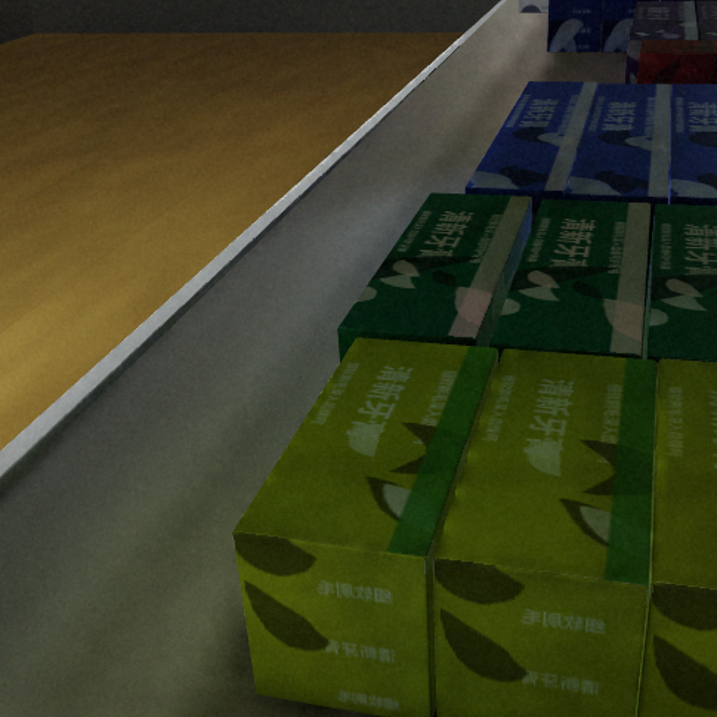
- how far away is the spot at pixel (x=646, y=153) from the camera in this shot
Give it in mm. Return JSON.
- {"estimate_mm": 359}
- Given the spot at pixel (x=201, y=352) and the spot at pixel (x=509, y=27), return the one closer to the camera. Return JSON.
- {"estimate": "spot at pixel (x=201, y=352)"}
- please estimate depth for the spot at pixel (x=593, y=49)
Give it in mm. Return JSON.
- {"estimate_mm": 741}
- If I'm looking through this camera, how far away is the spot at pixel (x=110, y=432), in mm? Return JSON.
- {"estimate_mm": 281}
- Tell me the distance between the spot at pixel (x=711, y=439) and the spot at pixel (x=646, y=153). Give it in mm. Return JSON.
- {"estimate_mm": 200}
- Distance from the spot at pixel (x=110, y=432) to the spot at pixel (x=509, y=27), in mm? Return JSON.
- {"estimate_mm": 697}
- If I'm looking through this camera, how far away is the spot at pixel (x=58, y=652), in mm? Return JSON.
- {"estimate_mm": 203}
